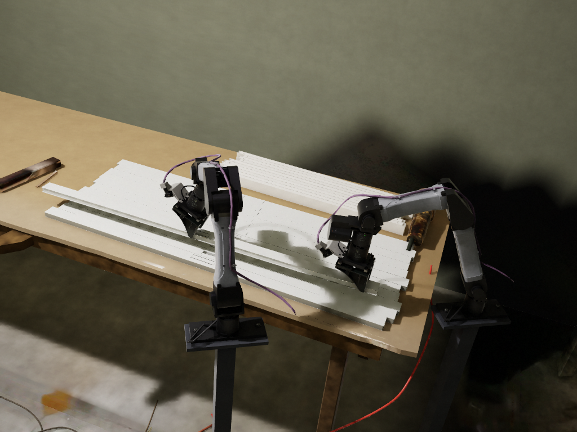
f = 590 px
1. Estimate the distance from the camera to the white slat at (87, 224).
2.01 m
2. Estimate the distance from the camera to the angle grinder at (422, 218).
2.17 m
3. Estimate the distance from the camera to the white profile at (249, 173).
2.38 m
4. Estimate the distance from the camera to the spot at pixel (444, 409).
2.05 m
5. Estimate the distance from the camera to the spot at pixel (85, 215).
2.06 m
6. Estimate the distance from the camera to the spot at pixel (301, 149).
3.21 m
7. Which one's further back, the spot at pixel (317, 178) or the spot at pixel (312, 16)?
The spot at pixel (312, 16)
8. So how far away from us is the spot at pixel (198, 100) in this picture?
3.30 m
